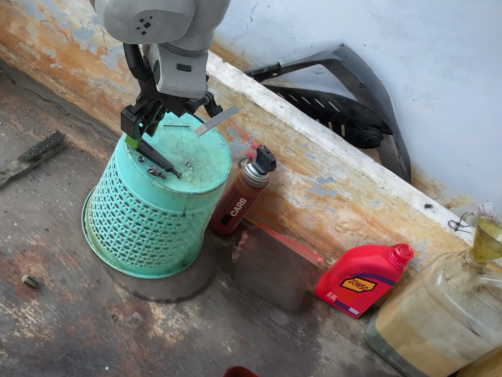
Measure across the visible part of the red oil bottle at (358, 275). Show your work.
Physical span ≈ 11.4 cm
Opposite edges: (339, 256), (379, 296)
Apparent span = √((379 - 339)² + (296 - 256)²) = 57 px
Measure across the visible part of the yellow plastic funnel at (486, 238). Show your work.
Physical span ≈ 8.0 cm
Opposite edges: (486, 215), (486, 262)
Apparent span = 262 - 215 = 47 px
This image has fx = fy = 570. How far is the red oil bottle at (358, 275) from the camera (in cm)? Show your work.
Depth = focal length · physical span / apparent span = 570 · 11.4 / 57 = 114.0 cm
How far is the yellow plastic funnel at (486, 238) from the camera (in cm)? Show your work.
Depth = focal length · physical span / apparent span = 570 · 8.0 / 47 = 97.0 cm
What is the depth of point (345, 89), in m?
1.125
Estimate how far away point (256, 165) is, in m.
1.093
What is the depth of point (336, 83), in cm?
112.5
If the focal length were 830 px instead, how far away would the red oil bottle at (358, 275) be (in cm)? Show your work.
Depth = focal length · physical span / apparent span = 830 · 11.4 / 57 = 166.0 cm
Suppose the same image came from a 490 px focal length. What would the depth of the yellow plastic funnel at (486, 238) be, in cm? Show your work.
Depth = focal length · physical span / apparent span = 490 · 8.0 / 47 = 83.4 cm
